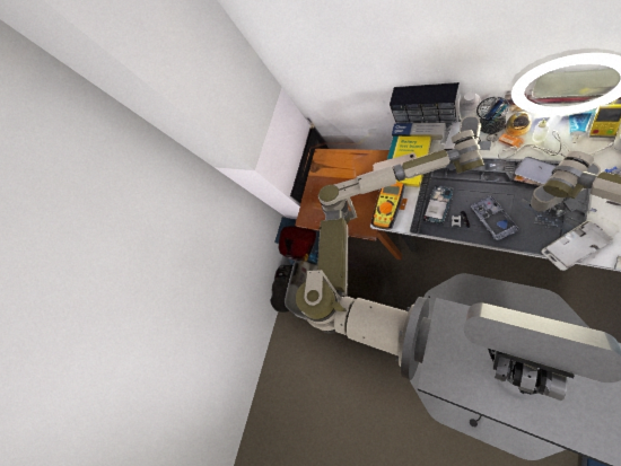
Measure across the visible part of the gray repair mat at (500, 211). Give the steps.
Actual size ≈ 30.9 cm
Edge pixels: (494, 247), (509, 159)
Apparent size = √((509 - 494)² + (247 - 159)²) = 89 px
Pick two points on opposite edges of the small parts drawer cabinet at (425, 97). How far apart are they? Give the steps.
Actual size ≈ 14.3 cm
Edge pixels: (425, 84), (425, 122)
Apparent size = 122 - 84 = 38 px
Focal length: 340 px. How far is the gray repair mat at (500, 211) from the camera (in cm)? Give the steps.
Depth = focal length × actual size / apparent size = 340 × 30.9 / 89 = 118.0 cm
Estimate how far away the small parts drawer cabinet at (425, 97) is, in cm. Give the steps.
Depth = focal length × actual size / apparent size = 340 × 14.3 / 38 = 127.9 cm
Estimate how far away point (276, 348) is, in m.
2.212
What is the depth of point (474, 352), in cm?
57.1
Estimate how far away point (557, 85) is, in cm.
103.9
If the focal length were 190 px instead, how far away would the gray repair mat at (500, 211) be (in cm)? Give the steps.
Depth = focal length × actual size / apparent size = 190 × 30.9 / 89 = 66.0 cm
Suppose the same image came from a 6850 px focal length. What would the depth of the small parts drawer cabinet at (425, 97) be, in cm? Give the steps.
Depth = focal length × actual size / apparent size = 6850 × 14.3 / 38 = 2577.8 cm
